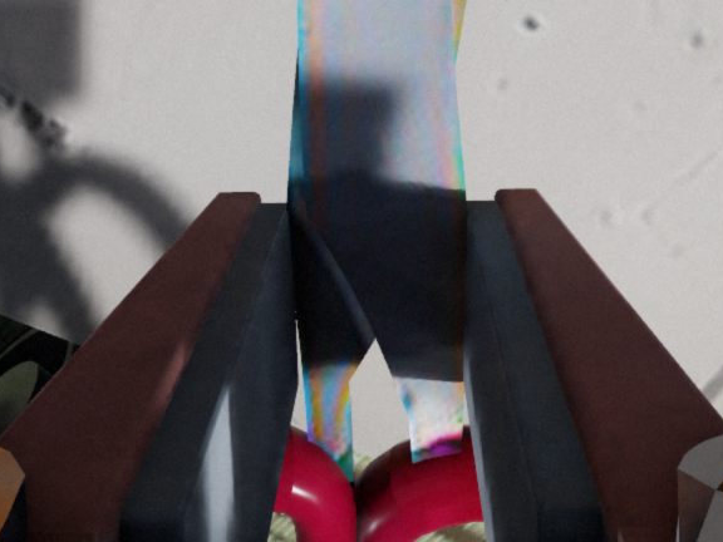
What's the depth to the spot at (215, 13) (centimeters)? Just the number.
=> 21.5
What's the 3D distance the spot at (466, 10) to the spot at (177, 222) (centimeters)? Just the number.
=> 7.6
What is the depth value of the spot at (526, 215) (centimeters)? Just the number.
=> 9.9
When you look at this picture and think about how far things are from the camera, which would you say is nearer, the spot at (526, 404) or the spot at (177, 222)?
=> spot at (526, 404)
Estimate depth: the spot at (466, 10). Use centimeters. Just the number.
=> 21.4
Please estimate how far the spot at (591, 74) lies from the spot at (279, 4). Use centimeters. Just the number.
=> 6.2
